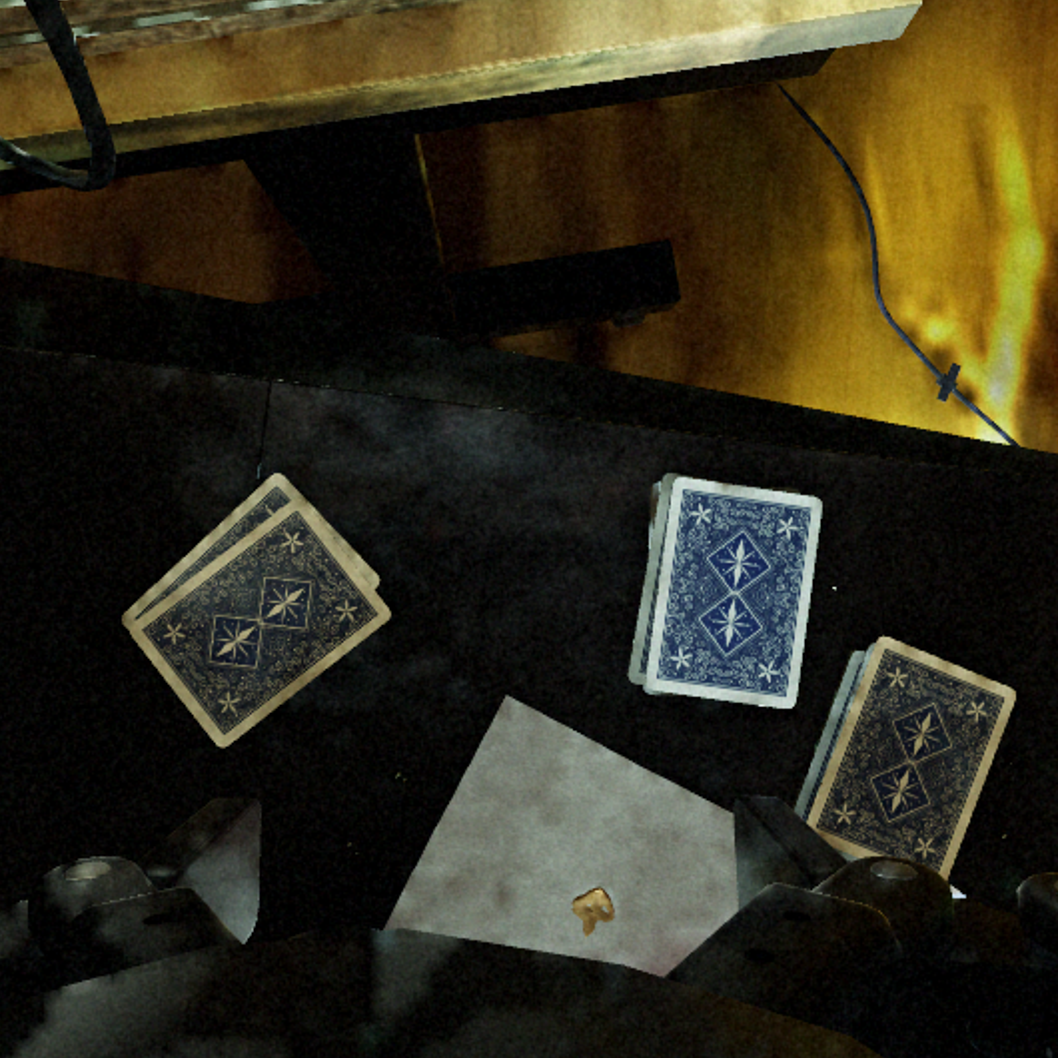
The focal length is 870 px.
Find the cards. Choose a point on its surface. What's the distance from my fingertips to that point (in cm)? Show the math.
Where the fingertips would meet: pixel (499, 832), depth ≈ 15.7 cm
Cards: pixel (232, 653), depth ≈ 35.7 cm
Ahead = object depth - fingertip depth = 35.7 - 15.7 = 20.0 cm
Right of the fingertips ≈ -11.5 cm
Down from the fingertips ≈ 0.8 cm
Straight-line distance = √(ahead² + right² + down²) = √(20.0² + (-11.5)² + 0.8²) = 23.1 cm
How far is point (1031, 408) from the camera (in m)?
1.13
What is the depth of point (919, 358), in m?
1.13
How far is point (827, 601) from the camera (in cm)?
37.0
